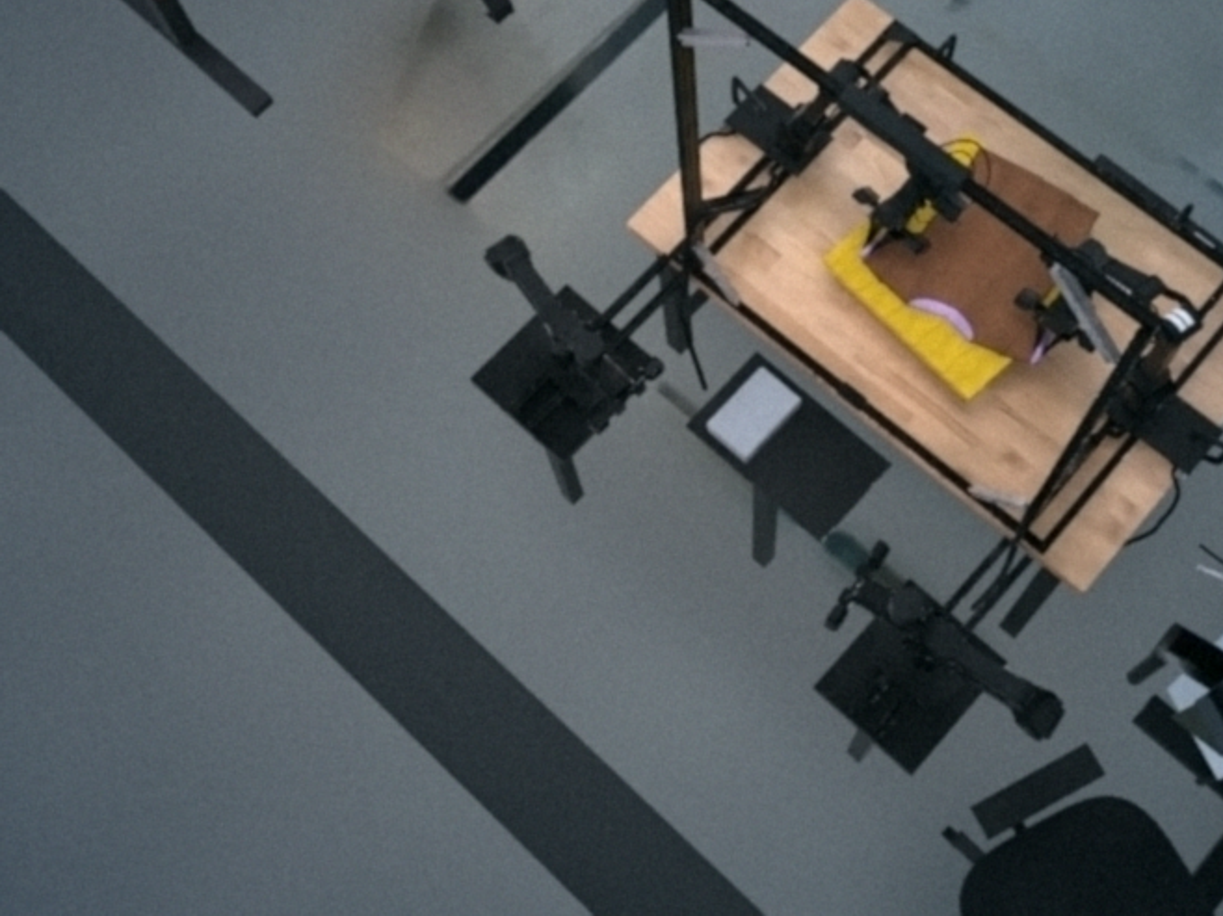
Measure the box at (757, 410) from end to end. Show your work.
Physical size ≈ 17.4 cm
Opposite edges: (724, 444), (784, 384)
Size in pixels = √((784 - 724)² + (444 - 384)²) = 85 px
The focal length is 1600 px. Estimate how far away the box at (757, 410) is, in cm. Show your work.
Distance = focal length · physical size / size in pixels = 1600 · 17.4 / 85 = 327.5 cm
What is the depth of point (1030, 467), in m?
3.24
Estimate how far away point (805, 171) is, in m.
3.48
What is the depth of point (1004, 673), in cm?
289.0
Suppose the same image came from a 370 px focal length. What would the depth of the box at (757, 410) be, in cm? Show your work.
Distance = focal length · physical size / size in pixels = 370 · 17.4 / 85 = 75.7 cm
